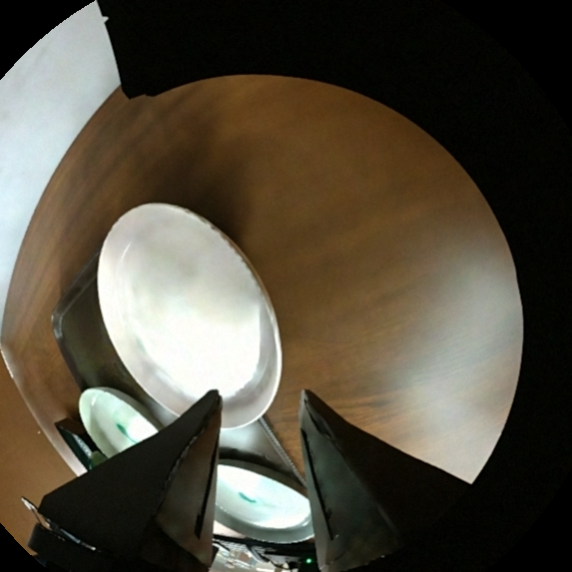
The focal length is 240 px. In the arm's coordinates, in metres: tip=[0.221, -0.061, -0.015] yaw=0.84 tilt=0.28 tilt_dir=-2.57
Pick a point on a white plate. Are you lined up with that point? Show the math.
White plate: at (178, 279)
Going straight down, the gripper lands at: (279, 361)
Offset right in the picture ~ -0.082 m
Offset up in the picture ~ 0.036 m
Picture right, in the arm's axes = (cos(yaw), sin(yaw)) = (cos(0.84), sin(0.84)) = (0.667, 0.745)
Picture up, in the arm's axes = (-sin(yaw), cos(yaw)) = (-0.745, 0.667)
Move = offset right * picture right + offset up * picture up = -0.082 * (0.667, 0.745) + 0.036 * (-0.745, 0.667) = (-0.082, -0.037) m
New position = tip + move = (0.221, -0.061) + (-0.082, -0.037) = (0.139, -0.098) m
Distance to move = sqrt((-0.082)**2 + (-0.037)**2) = 0.090 m
Lined up (within 0.02 m)? 0.090 >= 0.02, so no
